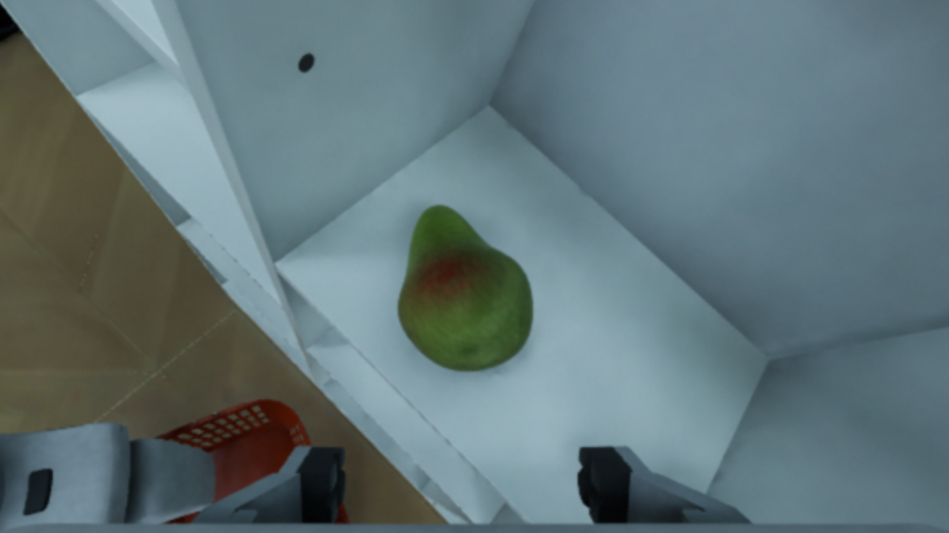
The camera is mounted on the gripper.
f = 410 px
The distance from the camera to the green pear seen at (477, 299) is 173 mm.
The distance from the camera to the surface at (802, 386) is 240 mm.
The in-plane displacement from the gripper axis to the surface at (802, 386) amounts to 207 mm right and 14 mm down.
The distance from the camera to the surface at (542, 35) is 261 mm.
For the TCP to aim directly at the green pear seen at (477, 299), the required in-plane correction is 9 mm right and 47 mm up.
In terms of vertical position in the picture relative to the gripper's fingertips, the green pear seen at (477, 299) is further up.
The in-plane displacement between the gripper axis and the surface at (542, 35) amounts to 58 mm right and 202 mm up.
